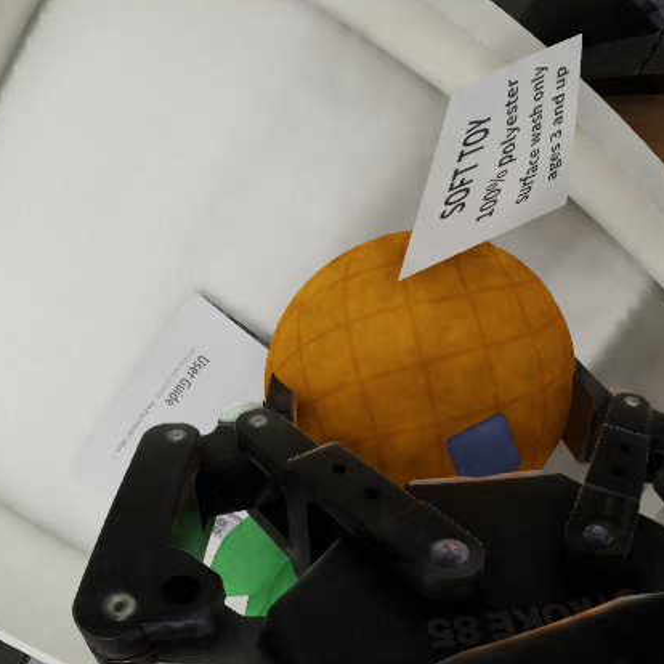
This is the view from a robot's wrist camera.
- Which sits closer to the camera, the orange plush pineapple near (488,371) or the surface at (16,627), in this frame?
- the orange plush pineapple near (488,371)
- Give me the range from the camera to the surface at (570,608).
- roughly 6.6 cm
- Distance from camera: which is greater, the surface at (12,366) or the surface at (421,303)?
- the surface at (12,366)
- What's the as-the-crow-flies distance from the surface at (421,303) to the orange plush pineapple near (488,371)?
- roughly 2.3 cm
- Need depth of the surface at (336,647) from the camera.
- roughly 6.3 cm
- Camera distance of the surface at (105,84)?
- roughly 21.4 cm
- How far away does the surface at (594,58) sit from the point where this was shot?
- roughly 37.7 cm
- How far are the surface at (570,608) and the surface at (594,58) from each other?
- roughly 46.4 cm
